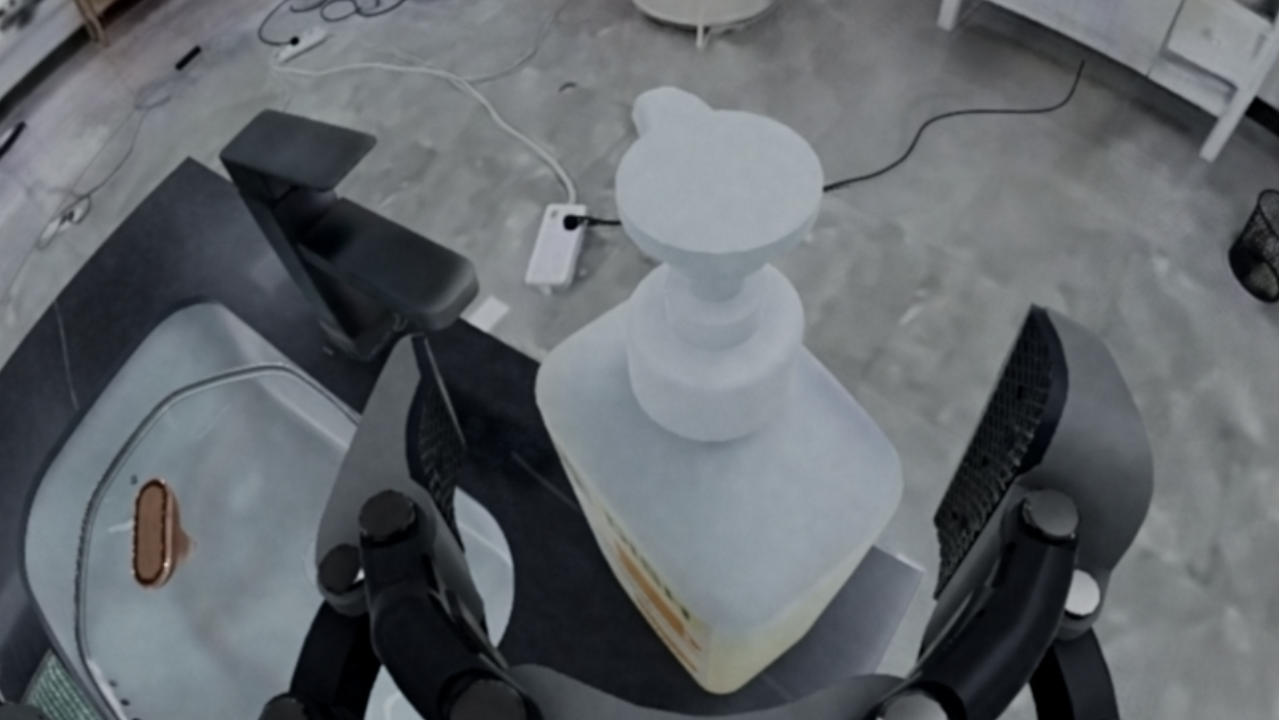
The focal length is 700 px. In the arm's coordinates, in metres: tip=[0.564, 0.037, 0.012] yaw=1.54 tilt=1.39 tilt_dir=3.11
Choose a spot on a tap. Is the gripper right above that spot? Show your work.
Tap: at (276, 145)
Going straight down, the gripper lands at: (717, 339)
Error right in the image ≈ -0.235 m
Error up in the image ≈ 0.178 m
Image right, in the arm's axes = (cos(yaw), sin(yaw)) = (cos(1.54), sin(1.54)) = (0.031, 1.000)
Image up, in the arm's axes = (-sin(yaw), cos(yaw)) = (-1.000, 0.031)
Move = error right × image right + error up × image up = -0.235 × (0.031, 1.000) + 0.178 × (-1.000, 0.031) = (-0.185, -0.229) m
New position = tip + move = (0.564, 0.037) + (-0.185, -0.229) = (0.379, -0.192) m
Length of the move = √((-0.185)² + (-0.229)²) = 0.294 m
Lined up (within 0.02 m)? 0.294 ≥ 0.02, so no
